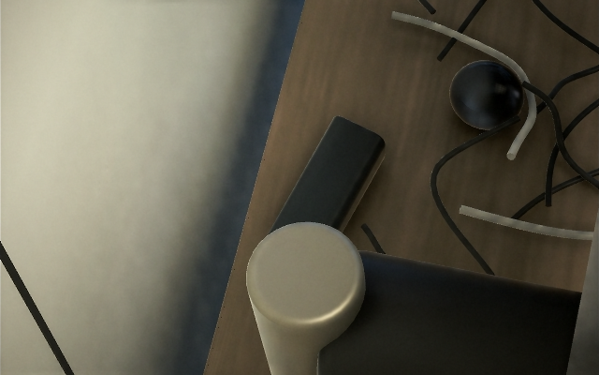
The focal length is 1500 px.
> how far is the black cables at pixel (460, 149) from the white cable at pixel (508, 221) in real life
[centimetres] Roughly is fine.
I'd say 7 cm.
> Let me know the depth of the white cable at pixel (508, 221). [centimetres] Roughly is fine.
About 93 cm from the camera.
> How much more distant than the point at (505, 292) is the black hub at pixel (350, 161) in centimetres? Roughly is fine.
The black hub at pixel (350, 161) is farther by 36 cm.
> What's the distance to the black cables at pixel (460, 149) from the camera position in centimetres? Roughly is fine.
About 98 cm.
> At what distance from the camera does the point at (520, 285) appear in centimetres? Roughly is fine.
Estimated at 62 cm.
> Which is the more faraway one, the point at (424, 225) or the point at (331, 366)?
The more distant is the point at (424, 225).
> Is the point at (463, 100) more than 50 cm from where the picture was taken?
yes
> Based on this photo, what's the distance between the point at (366, 121) and the point at (505, 292) in centimetres? Roughly is fine.
~42 cm
